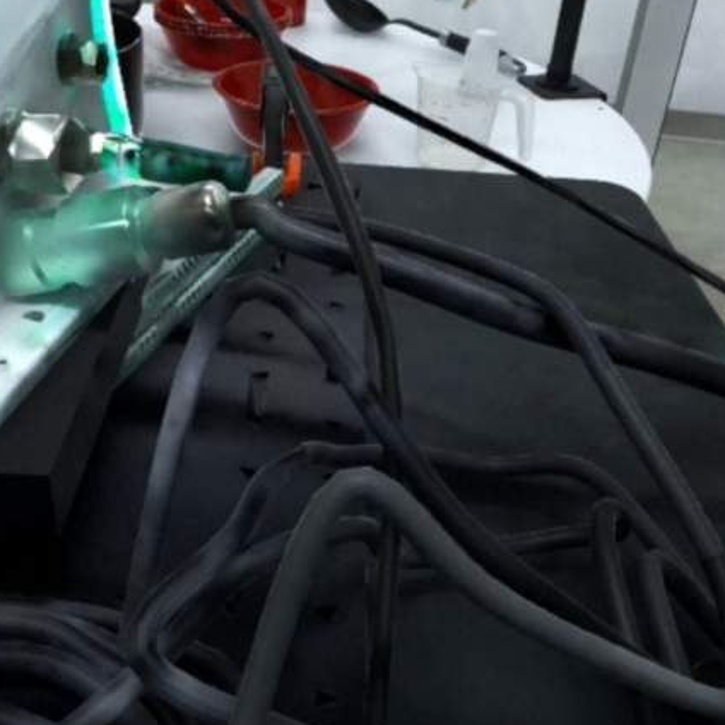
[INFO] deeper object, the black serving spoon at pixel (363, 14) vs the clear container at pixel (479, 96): the black serving spoon
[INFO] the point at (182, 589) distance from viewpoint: 178 mm
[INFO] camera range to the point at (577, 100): 1087 mm
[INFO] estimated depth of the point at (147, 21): 1242 mm
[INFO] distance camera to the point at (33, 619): 194 mm
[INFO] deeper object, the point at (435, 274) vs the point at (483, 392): the point at (483, 392)
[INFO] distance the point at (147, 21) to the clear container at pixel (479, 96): 632 mm
